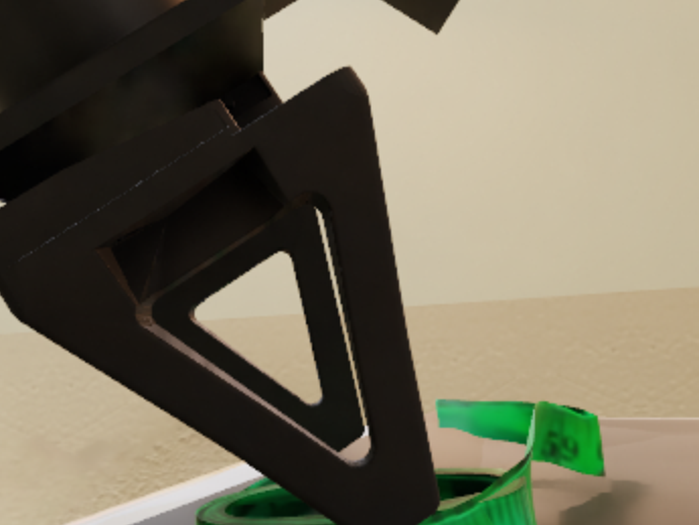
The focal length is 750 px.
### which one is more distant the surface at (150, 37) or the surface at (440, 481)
the surface at (440, 481)

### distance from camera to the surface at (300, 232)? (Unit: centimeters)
22.8 cm

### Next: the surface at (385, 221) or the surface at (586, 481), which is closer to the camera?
the surface at (385, 221)

